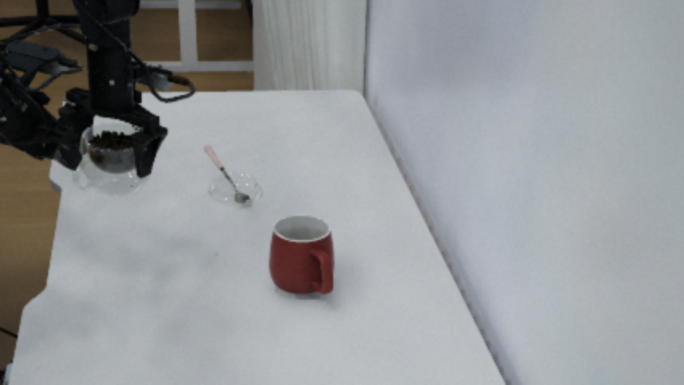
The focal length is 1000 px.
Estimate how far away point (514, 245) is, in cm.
124.6
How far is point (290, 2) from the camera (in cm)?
218.1
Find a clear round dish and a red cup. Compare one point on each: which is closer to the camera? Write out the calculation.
Clear round dish: at (229, 197), depth ≈ 162.3 cm
Red cup: at (313, 266), depth ≈ 138.2 cm
Depths: 138.2 < 162.3
Closer to the camera: red cup
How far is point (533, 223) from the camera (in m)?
1.173
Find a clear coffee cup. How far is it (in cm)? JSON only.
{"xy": [124, 181], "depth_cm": 135.8}
